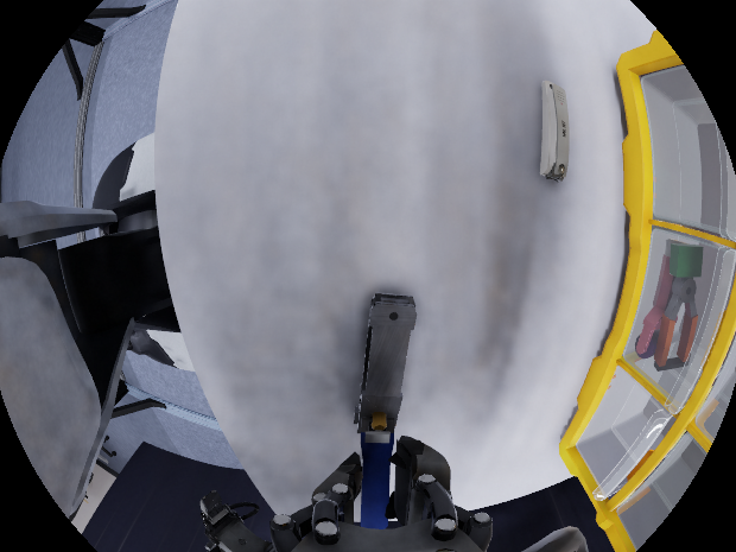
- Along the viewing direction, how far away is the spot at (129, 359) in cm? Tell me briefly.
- Maybe 95.7 centimeters.
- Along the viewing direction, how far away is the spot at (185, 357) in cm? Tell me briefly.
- Maybe 51.6 centimeters.
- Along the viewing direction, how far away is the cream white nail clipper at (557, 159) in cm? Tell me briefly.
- Maybe 11.6 centimeters.
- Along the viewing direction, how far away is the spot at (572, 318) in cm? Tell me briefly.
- Maybe 16.2 centimeters.
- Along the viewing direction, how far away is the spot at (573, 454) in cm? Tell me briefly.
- Maybe 17.5 centimeters.
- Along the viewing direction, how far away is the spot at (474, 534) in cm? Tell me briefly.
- Maybe 6.3 centimeters.
